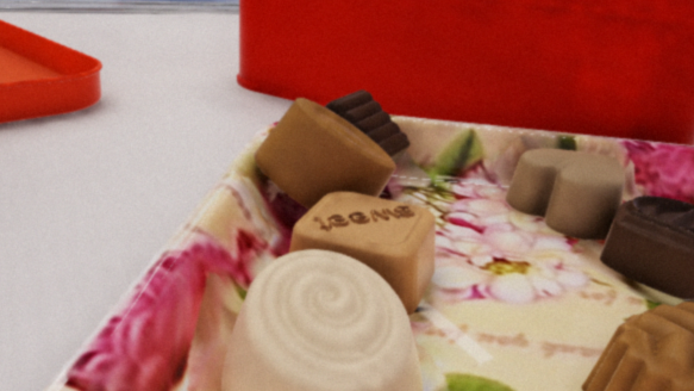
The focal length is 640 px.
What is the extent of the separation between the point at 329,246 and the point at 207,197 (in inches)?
1.05

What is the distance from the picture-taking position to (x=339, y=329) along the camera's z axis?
0.08m

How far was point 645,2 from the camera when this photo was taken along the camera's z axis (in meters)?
0.18

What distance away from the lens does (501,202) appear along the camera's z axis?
16.6cm

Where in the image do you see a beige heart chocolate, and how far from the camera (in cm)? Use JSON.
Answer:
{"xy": [575, 182], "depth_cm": 14.6}

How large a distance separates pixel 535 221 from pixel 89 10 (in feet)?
1.25

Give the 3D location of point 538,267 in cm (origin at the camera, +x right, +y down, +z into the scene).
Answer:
(4.0, 1.5, 13.4)

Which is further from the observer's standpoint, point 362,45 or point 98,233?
point 362,45

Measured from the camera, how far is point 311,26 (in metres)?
0.24

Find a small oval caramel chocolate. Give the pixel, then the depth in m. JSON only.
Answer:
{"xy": [311, 162], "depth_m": 0.134}

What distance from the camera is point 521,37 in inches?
8.01

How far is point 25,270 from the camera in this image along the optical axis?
0.13 metres

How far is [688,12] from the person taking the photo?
180 mm

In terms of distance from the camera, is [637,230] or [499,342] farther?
[637,230]

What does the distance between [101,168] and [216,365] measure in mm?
101

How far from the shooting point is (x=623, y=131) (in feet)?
0.64

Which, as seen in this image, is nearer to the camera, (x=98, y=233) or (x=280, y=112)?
(x=98, y=233)

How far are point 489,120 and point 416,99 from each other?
0.03 metres

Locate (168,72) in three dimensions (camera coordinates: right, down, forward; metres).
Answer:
(-0.080, -0.055, 0.287)
